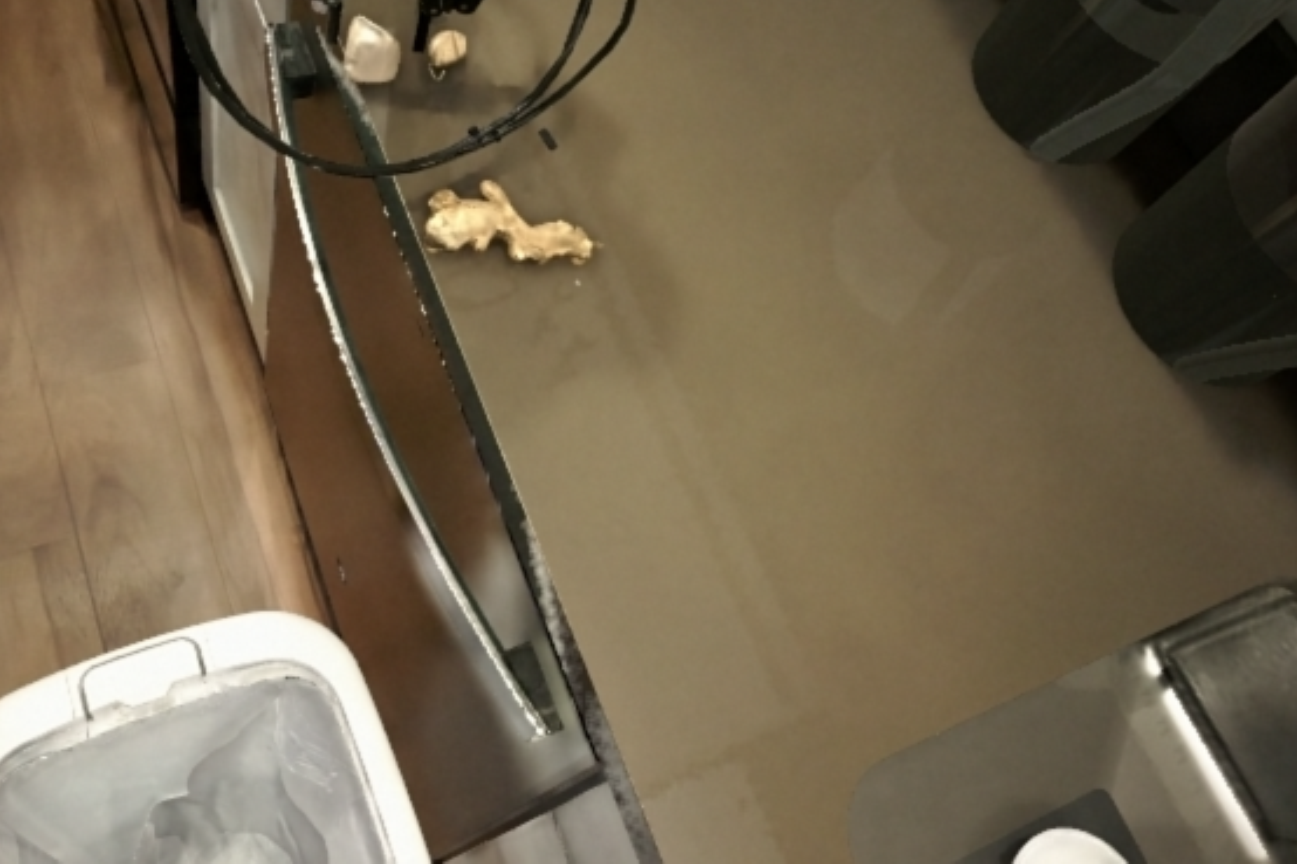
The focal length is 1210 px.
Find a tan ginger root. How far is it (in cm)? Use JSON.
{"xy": [453, 235], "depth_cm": 73.4}
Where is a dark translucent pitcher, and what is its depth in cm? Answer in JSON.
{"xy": [1113, 50], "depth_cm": 80.1}
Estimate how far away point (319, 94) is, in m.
0.92
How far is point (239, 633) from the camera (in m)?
0.94
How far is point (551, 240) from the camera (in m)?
0.75
